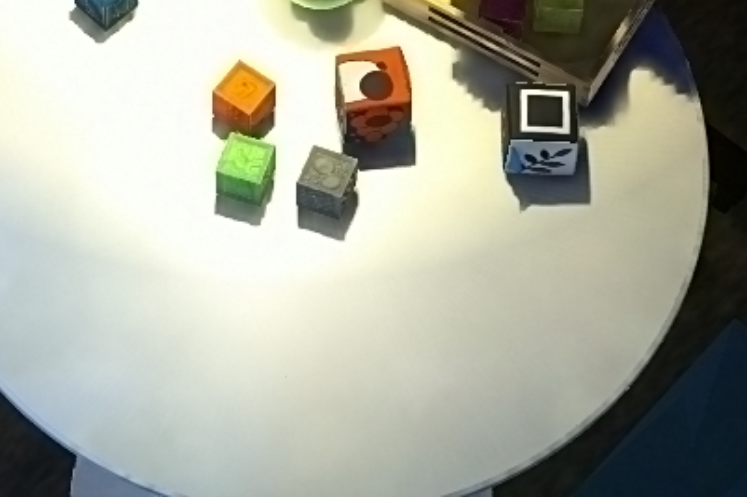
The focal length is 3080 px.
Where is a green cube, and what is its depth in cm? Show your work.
Pixel: (235, 168)
Edges: (235, 198), (255, 139)
Span in the image = sqrt((255 - 235)^2 + (198 - 139)^2) = 62 px
True span: about 7.2 cm
Distance from the camera = focal length * true span / span in the image = 3080 * 7.2 / 62 = 357.7 cm
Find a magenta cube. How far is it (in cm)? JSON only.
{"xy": [503, 0], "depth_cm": 357.0}
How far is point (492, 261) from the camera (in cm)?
345.0
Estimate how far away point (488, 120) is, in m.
3.548
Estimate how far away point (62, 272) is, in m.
3.431
